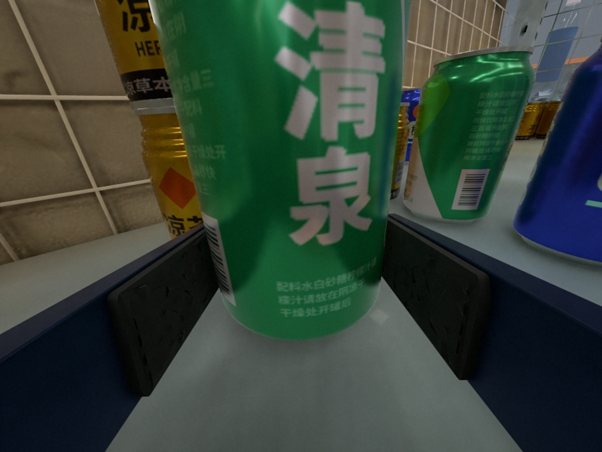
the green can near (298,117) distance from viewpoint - 4.4 centimeters
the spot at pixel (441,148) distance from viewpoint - 16.0 centimeters
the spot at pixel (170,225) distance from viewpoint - 12.7 centimeters
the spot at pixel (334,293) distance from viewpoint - 6.3 centimeters
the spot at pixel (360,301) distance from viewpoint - 7.0 centimeters
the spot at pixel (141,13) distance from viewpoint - 8.6 centimeters
